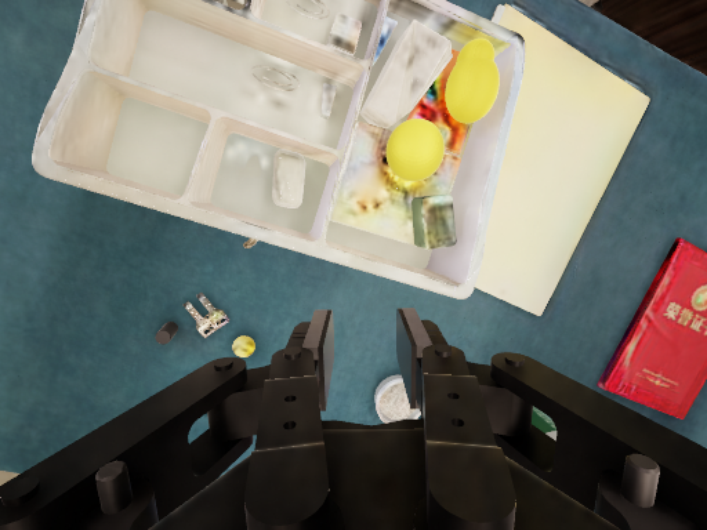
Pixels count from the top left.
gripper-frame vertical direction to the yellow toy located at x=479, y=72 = up
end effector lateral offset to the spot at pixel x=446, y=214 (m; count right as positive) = 0.047
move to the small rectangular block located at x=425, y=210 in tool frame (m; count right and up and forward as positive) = (0.035, 0.042, 0.076)
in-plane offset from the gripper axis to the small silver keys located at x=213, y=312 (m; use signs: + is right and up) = (-0.157, -0.086)
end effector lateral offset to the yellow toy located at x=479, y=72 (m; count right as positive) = 0.059
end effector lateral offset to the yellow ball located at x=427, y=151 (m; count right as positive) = 0.033
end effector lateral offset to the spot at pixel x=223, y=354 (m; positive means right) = -0.151
